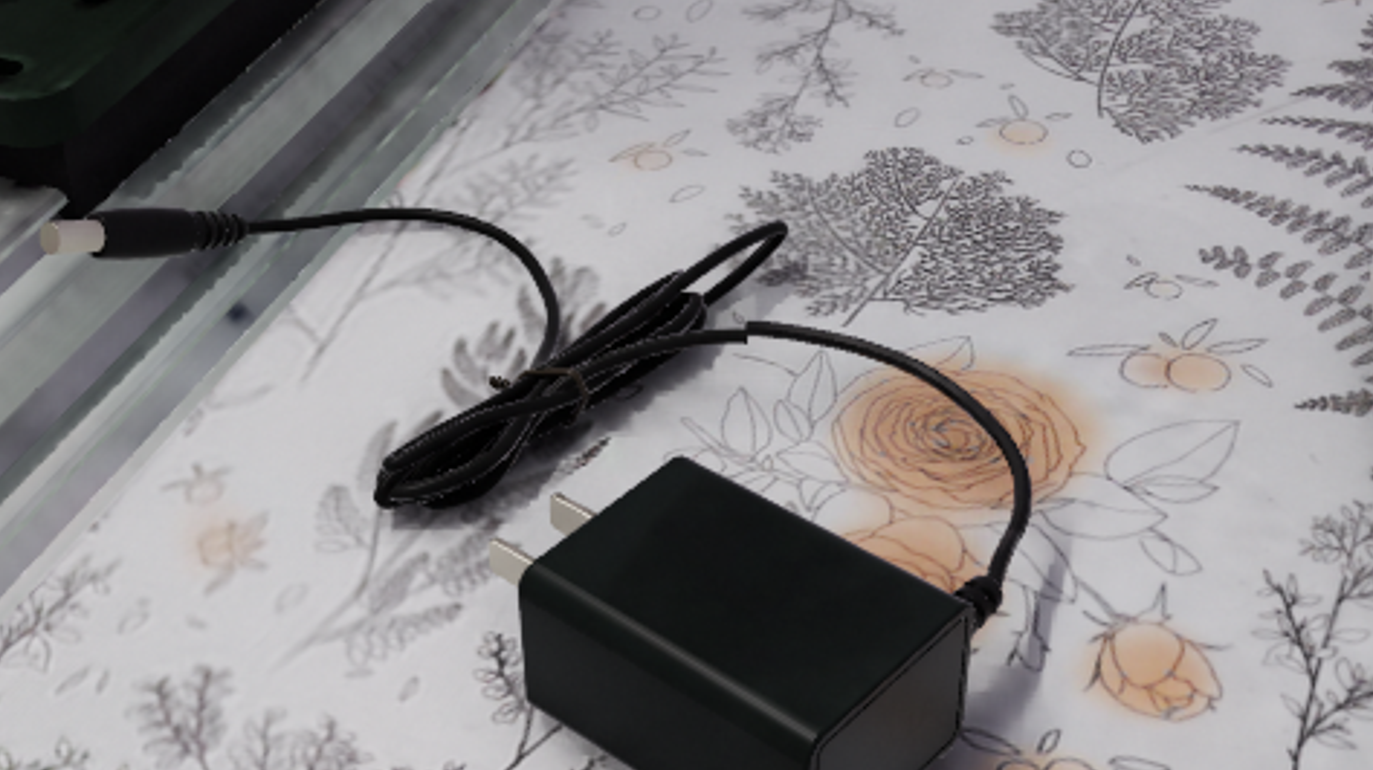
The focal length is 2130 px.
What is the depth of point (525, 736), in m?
0.29
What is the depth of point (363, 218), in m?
0.40
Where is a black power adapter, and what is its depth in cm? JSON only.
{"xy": [766, 675], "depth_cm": 26.2}
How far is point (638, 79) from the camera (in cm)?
43.9
